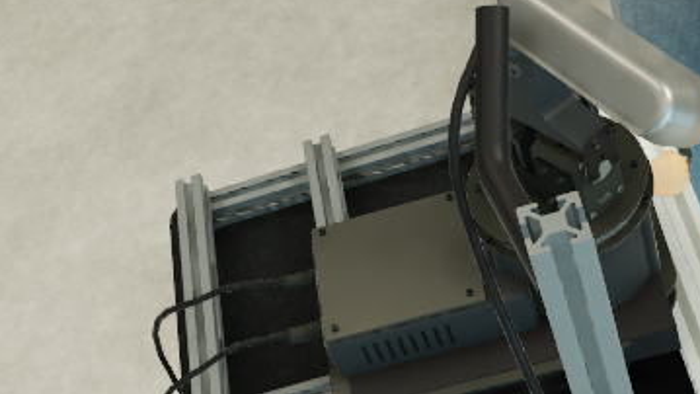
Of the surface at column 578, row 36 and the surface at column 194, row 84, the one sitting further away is the surface at column 194, row 84.
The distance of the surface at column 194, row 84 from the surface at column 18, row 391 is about 2 ft.
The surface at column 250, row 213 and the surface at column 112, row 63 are 4 ft apart.
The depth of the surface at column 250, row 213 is 3 ft.
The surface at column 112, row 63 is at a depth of 7 ft.
